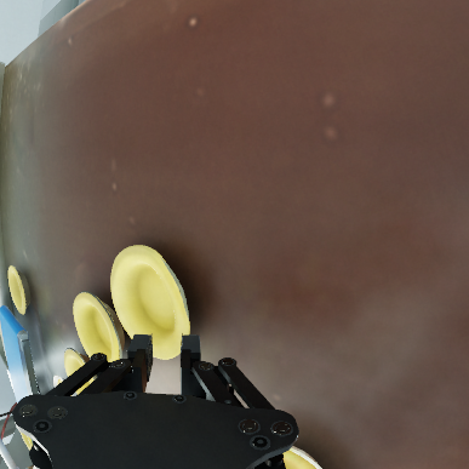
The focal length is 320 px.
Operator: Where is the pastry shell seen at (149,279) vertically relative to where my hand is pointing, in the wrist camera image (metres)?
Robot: 0.013 m up
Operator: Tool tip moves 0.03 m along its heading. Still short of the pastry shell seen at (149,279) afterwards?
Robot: yes
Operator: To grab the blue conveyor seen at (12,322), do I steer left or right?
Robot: left
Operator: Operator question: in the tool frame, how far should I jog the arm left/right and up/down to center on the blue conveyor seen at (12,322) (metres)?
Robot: 0.258 m to the left, 0.130 m down
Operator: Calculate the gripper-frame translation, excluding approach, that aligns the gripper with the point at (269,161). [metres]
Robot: 0.049 m to the right, 0.090 m up
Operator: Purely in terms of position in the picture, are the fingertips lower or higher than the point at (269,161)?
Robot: lower
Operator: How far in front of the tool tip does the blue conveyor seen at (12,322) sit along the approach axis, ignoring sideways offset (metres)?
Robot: 0.228 m
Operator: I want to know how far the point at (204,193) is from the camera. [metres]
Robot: 0.172 m
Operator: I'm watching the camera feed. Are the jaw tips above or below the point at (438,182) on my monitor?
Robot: below
